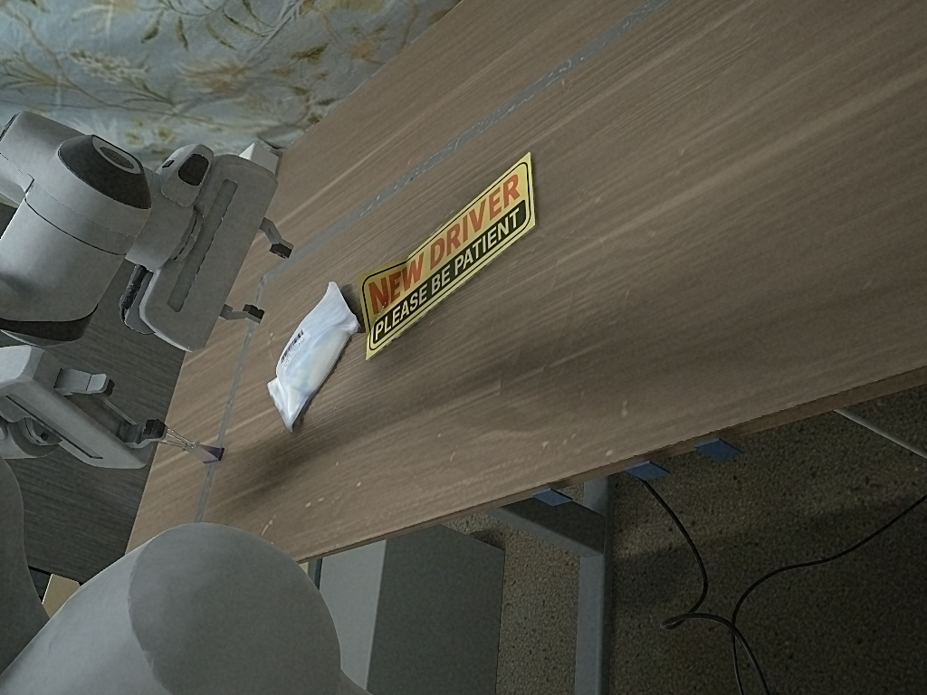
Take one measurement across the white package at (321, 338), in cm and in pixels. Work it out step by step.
True size ≈ 15.8 cm
Opposite edges: (278, 408), (345, 301)
Size in the image = √((345 − 278)² + (408 − 301)²) = 126 px
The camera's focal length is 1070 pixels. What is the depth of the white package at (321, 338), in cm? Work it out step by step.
Depth = focal length × true size ÷ size in the image = 1070 × 15.8 ÷ 126 = 134.2 cm
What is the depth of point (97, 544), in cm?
269.3
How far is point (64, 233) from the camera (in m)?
0.88
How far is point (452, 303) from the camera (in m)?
1.08
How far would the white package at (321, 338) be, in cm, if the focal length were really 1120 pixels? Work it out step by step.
Depth = focal length × true size ÷ size in the image = 1120 × 15.8 ÷ 126 = 140.4 cm
